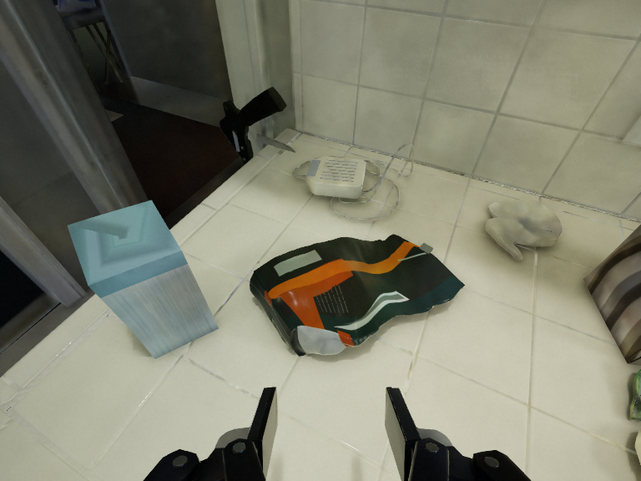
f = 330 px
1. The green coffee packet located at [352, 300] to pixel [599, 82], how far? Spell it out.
Four hundred seventeen millimetres.
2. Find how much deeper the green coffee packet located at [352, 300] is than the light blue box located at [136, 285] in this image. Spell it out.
Sixty-eight millimetres.
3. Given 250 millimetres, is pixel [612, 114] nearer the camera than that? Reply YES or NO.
NO.
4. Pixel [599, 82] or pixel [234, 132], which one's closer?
Pixel [599, 82].
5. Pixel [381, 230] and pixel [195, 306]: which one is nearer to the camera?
Pixel [195, 306].
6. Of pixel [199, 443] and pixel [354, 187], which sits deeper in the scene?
Pixel [354, 187].
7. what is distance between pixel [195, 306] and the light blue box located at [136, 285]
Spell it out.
Sixty-eight millimetres.
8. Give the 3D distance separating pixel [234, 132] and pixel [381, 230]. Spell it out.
Three hundred thirty-seven millimetres.
